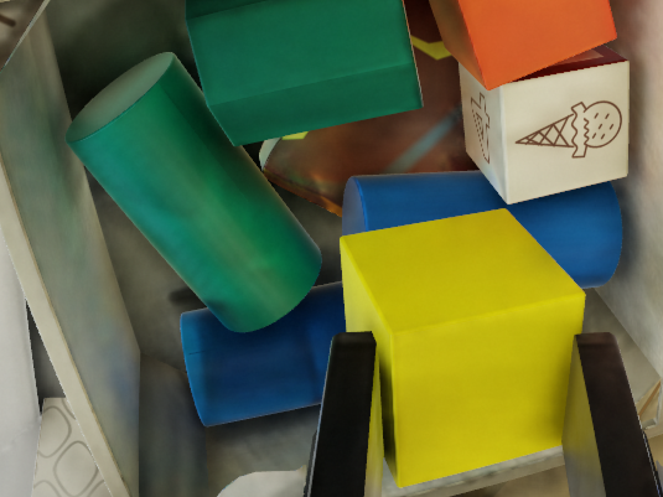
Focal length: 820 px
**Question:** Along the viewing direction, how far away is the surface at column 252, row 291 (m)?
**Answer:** 0.180 metres

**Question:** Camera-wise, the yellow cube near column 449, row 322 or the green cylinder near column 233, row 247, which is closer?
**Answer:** the yellow cube

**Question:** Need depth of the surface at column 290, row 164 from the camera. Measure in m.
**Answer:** 0.186 metres

